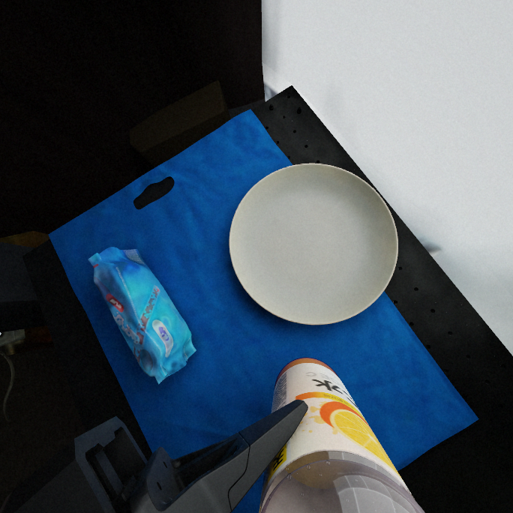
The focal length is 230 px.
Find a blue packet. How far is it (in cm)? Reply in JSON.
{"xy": [127, 272], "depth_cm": 26.2}
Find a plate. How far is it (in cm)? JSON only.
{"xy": [295, 252], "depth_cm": 30.2}
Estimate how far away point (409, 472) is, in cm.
24.9
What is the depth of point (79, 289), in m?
0.332
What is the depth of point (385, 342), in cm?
27.2
